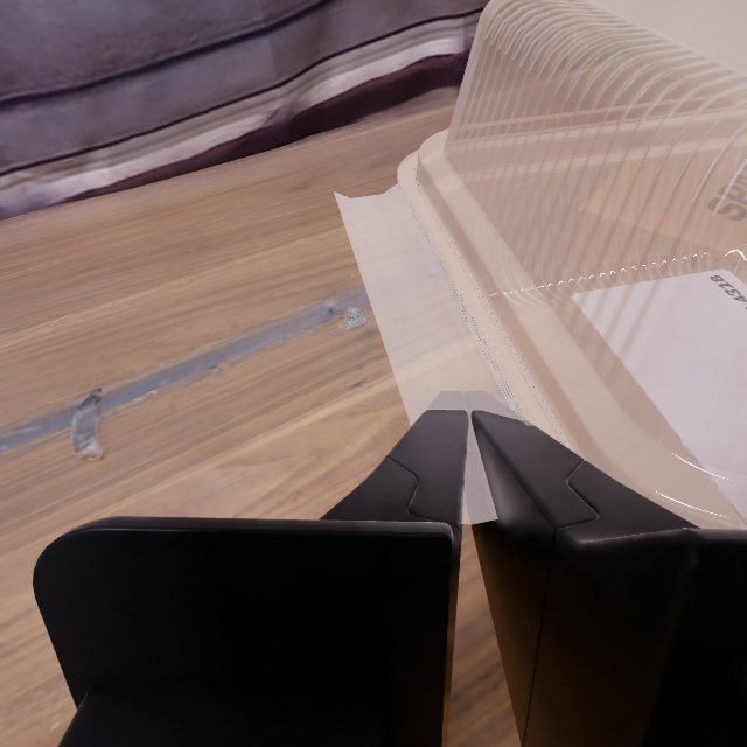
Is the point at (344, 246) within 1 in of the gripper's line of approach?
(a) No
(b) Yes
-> a
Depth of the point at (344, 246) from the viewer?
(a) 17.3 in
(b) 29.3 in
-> a
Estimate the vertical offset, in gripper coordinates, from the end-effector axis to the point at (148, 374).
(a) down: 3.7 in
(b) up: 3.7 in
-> a
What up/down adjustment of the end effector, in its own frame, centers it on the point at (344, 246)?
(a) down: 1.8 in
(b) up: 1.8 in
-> a
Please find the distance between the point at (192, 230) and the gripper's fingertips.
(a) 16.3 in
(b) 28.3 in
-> a
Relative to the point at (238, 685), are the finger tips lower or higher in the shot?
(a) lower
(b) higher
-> b
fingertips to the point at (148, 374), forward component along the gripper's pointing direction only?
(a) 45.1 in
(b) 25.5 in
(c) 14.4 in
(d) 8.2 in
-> d
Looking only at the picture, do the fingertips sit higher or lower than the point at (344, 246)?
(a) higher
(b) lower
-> b
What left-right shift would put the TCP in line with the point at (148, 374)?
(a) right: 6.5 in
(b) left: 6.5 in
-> b
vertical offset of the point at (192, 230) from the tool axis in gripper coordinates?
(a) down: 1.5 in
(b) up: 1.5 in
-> a
